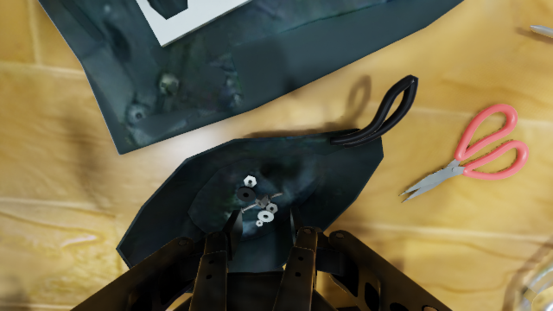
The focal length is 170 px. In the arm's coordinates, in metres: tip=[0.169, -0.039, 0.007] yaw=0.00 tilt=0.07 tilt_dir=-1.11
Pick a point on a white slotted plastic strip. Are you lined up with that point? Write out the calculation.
White slotted plastic strip: at (183, 26)
Going straight down, the gripper lands at: (267, 194)
Error right in the image ≈ -0.071 m
Error up in the image ≈ 0.177 m
Image right, in the arm's axes = (cos(yaw), sin(yaw)) = (cos(0.00), sin(0.00)) = (1.000, 0.000)
Image up, in the arm's axes = (-sin(yaw), cos(yaw)) = (0.000, 1.000)
Move = error right · image right + error up · image up = -0.071 · (1.000, 0.000) + 0.177 · (0.000, 1.000) = (-0.071, 0.177) m
Target = tip + move = (0.169, -0.039) + (-0.071, 0.177) = (0.098, 0.138) m
Length of the move = √((-0.071)² + 0.177²) = 0.191 m
Lined up (within 0.02 m)? 0.191 ≥ 0.02, so no
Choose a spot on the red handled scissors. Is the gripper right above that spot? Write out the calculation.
Red handled scissors: at (422, 188)
Going straight down, the gripper lands at: (267, 194)
Error right in the image ≈ 0.192 m
Error up in the image ≈ -0.003 m
Image right, in the arm's axes = (cos(yaw), sin(yaw)) = (cos(0.00), sin(0.00)) = (1.000, 0.000)
Image up, in the arm's axes = (-sin(yaw), cos(yaw)) = (0.000, 1.000)
Move = error right · image right + error up · image up = 0.192 · (1.000, 0.000) + (-0.003) · (0.000, 1.000) = (0.192, -0.003) m
Target = tip + move = (0.169, -0.039) + (0.192, -0.003) = (0.361, -0.042) m
Length of the move = √(0.192² + (-0.003)²) = 0.192 m
Lined up (within 0.02 m)? 0.192 ≥ 0.02, so no
